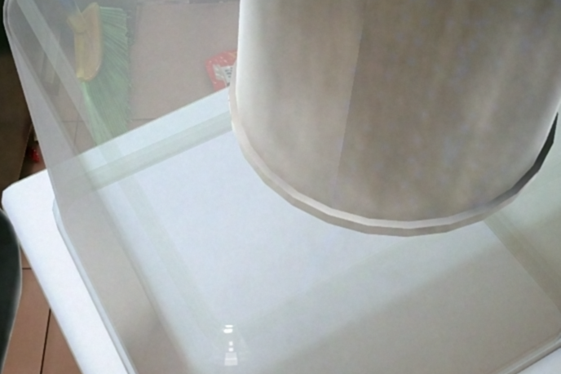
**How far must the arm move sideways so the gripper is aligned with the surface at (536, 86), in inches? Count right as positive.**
2.2

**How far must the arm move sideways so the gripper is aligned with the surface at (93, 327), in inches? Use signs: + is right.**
-2.7

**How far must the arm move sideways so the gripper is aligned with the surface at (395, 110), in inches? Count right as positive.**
1.0

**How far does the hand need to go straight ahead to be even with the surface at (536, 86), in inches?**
2.1

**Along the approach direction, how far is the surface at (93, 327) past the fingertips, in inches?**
6.4

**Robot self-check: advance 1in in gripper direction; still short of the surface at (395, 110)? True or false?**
true

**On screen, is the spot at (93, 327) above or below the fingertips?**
below

